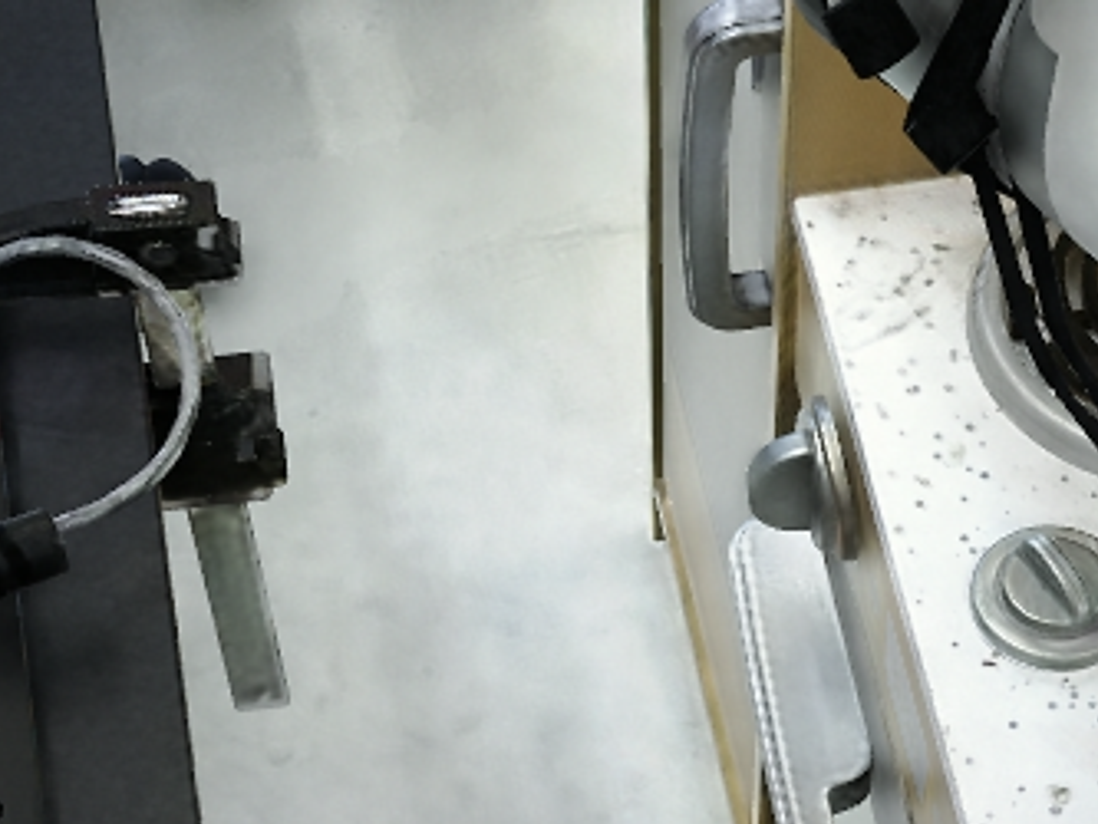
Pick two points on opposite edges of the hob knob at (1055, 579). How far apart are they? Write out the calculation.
True size ≈ 3.0 cm
Edges: (1055, 538), (1055, 632)
Size in the image = 632 - 538 = 94 px
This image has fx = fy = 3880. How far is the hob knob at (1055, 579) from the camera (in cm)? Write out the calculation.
Depth = focal length · true size / size in the image = 3880 · 3.0 / 94 = 123.8 cm
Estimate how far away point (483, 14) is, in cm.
212.4
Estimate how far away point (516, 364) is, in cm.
198.6
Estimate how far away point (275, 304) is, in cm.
199.8
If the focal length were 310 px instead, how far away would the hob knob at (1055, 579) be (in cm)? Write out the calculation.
Depth = focal length · true size / size in the image = 310 · 3.0 / 94 = 9.9 cm
